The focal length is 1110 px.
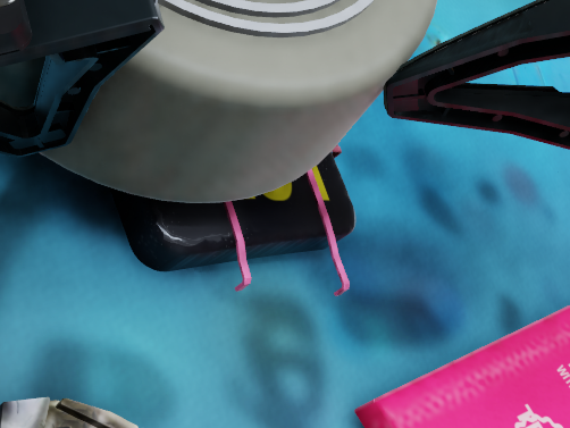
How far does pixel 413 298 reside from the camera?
1.188 feet

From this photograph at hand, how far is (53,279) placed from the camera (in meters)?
0.284

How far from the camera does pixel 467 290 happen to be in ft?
1.251

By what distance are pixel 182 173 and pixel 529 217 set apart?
19.4 cm

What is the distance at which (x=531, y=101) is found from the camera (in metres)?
0.289

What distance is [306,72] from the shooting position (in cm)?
25.5

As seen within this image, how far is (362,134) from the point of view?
15.25 inches

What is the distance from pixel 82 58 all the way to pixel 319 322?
15.1cm

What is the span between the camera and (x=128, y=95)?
25.0cm

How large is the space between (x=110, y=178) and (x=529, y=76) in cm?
25.5

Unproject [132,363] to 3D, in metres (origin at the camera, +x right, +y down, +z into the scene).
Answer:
(-0.038, 0.038, 0.285)

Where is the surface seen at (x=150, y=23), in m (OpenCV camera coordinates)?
(-0.022, -0.032, 0.190)

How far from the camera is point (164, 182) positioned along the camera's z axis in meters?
0.278

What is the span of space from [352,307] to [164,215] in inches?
2.95

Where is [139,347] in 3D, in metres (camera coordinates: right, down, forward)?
(-0.037, 0.034, 0.289)

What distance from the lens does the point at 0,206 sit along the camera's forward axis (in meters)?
0.285
